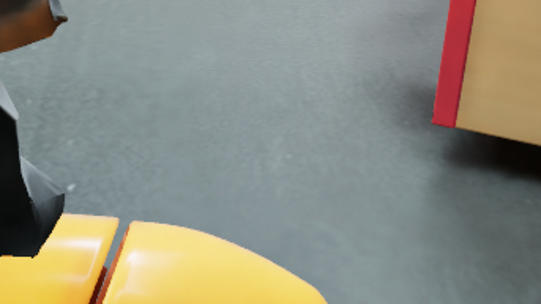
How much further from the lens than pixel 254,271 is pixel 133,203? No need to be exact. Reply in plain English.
Looks like 6cm.
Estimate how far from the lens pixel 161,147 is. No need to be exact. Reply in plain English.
Around 23cm.
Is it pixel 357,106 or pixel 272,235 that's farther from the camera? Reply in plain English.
Pixel 357,106 is further away.
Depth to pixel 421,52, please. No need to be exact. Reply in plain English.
Pixel 421,52 sits about 29cm away.
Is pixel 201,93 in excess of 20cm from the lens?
Yes.
